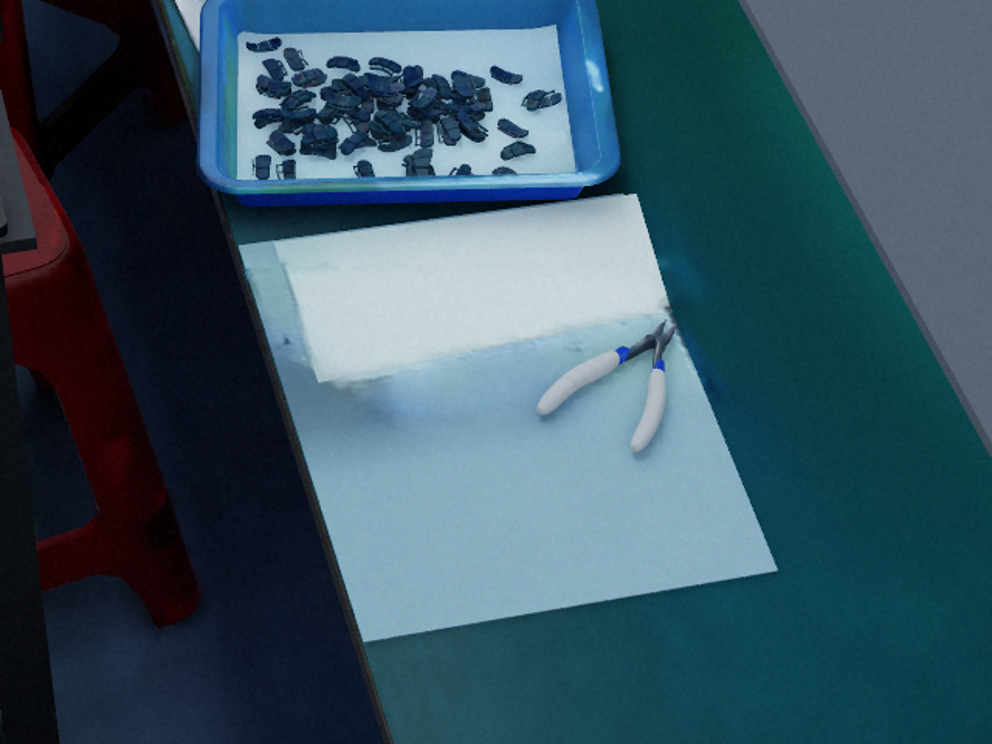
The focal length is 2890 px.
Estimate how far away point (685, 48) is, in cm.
242.4
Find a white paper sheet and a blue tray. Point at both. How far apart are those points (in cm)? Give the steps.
White paper sheet: pixel (530, 272), depth ≈ 221.1 cm
Blue tray: pixel (578, 27), depth ≈ 237.6 cm
Offset across the image ≈ 21.2 cm
Depth offset = 237.6 − 221.1 = 16.5 cm
Distance = √(offset across the image² + depth offset²) = √(21.2² + 16.5²) = 26.9 cm
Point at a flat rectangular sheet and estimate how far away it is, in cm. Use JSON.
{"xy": [462, 495], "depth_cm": 204.1}
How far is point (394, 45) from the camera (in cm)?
240.2
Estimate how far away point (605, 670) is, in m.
1.930
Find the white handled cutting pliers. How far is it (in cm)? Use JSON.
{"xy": [609, 360], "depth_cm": 212.5}
